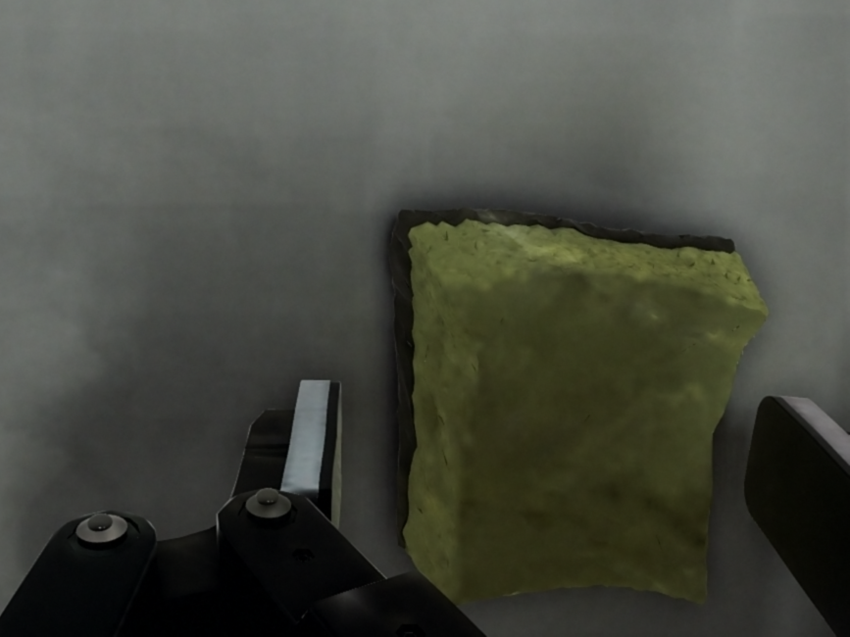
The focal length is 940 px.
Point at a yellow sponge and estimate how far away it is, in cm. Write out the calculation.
Pixel: (572, 347)
Edge pixels: (578, 222), (579, 586)
Apparent span = √((579 − 578)² + (586 − 222)²) = 364 px
Physical span ≈ 6.3 cm
Distance = focal length × physical span ÷ apparent span = 940 × 6.3 ÷ 364 = 16.3 cm
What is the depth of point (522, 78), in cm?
15.7
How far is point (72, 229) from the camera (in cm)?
16.6
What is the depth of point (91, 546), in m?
0.10
